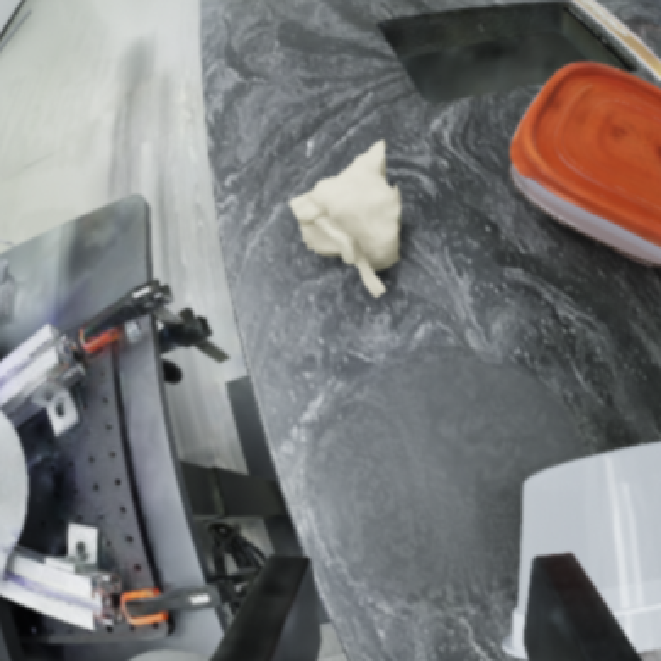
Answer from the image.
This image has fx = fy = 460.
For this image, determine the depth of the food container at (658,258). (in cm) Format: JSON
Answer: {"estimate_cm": 20.5}
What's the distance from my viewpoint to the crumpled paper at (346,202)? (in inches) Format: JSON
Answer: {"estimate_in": 10.1}
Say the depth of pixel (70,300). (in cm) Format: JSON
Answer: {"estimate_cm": 45.6}
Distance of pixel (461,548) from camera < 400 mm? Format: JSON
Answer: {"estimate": true}
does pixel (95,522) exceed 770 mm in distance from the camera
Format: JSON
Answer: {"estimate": false}
